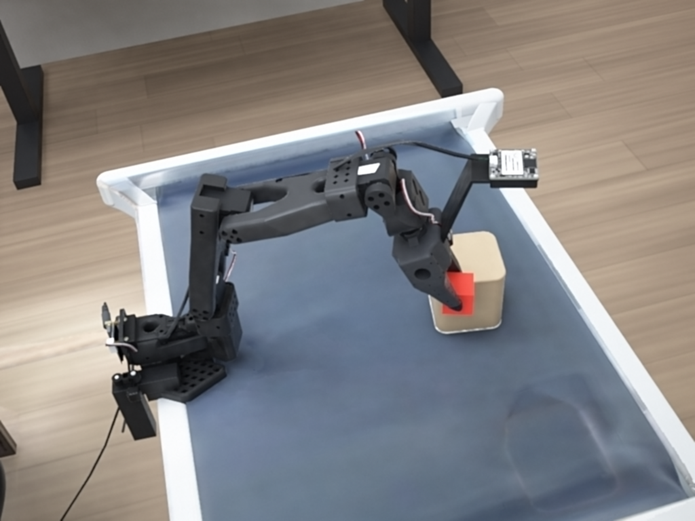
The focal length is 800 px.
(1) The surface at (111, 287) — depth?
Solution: 2.00 metres
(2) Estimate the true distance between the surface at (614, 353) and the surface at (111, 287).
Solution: 1.45 metres
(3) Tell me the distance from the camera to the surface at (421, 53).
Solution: 2.61 metres
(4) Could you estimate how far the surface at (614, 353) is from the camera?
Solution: 0.85 metres
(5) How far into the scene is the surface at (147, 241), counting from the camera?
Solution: 1.03 metres
